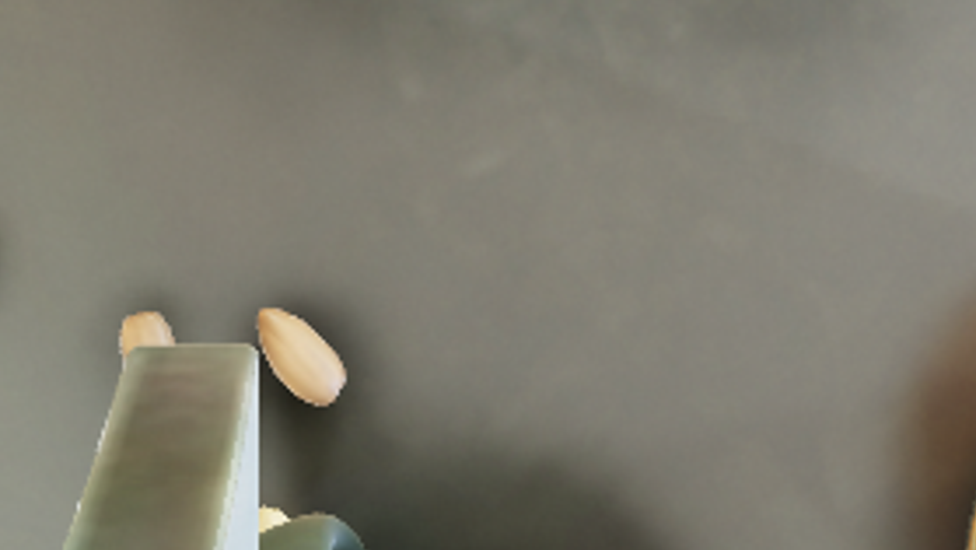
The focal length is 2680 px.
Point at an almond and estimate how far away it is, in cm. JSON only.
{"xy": [299, 362], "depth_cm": 43.5}
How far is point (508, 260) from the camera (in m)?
0.441
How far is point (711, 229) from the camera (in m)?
0.443
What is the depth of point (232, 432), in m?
0.140
